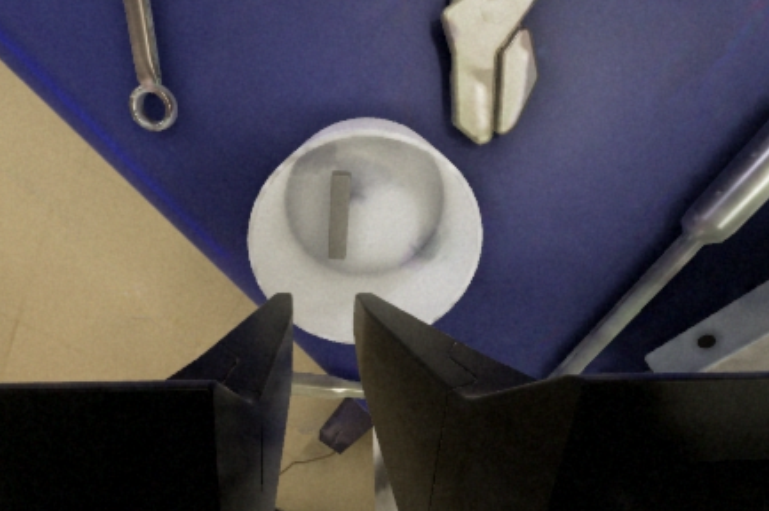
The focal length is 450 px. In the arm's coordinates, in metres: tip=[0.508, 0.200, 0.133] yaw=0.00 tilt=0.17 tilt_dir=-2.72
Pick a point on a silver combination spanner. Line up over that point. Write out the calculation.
Silver combination spanner: pixel (146, 62)
Spot straight below the gripper: (335, 228)
Gap right in the picture ≈ -0.067 m
Gap up in the picture ≈ 0.054 m
Picture right, in the arm's axes = (cos(yaw), sin(yaw)) = (cos(0.00), sin(0.00)) = (1.000, 0.000)
Picture up, in the arm's axes = (-sin(yaw), cos(yaw)) = (0.000, 1.000)
Move = gap right × picture right + gap up × picture up = -0.067 × (1.000, 0.000) + 0.054 × (0.000, 1.000) = (-0.067, 0.054) m
Goal = tip + move = (0.508, 0.200) + (-0.067, 0.054) = (0.441, 0.254) m
Distance to move = √((-0.067)² + 0.054²) = 0.086 m
Lined up before moving (within 0.02 m)? 0.086 ≥ 0.02, so no
